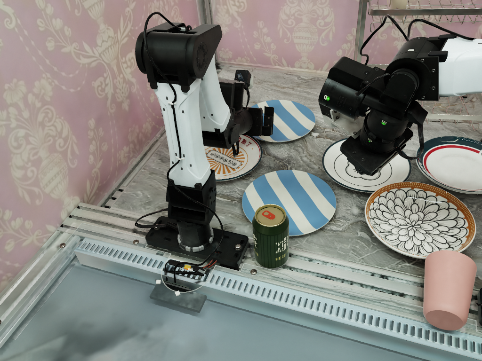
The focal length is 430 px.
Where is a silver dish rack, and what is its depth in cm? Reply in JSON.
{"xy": [421, 11], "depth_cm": 87.3}
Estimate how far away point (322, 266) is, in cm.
81.2
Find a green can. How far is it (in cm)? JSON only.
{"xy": [275, 222], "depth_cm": 74.9}
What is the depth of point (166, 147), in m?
1.13
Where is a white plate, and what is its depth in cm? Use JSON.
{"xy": [411, 227], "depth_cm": 85.7}
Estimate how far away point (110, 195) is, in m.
1.08
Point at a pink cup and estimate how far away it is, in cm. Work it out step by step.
Pixel: (450, 278)
Opposite edges: (446, 329), (451, 250)
Size in pixels = sqrt((451 - 446)^2 + (329 - 250)^2) = 79 px
Real size ≈ 12.7 cm
Depth = focal length * real size / size in pixels = 430 * 12.7 / 79 = 69.1 cm
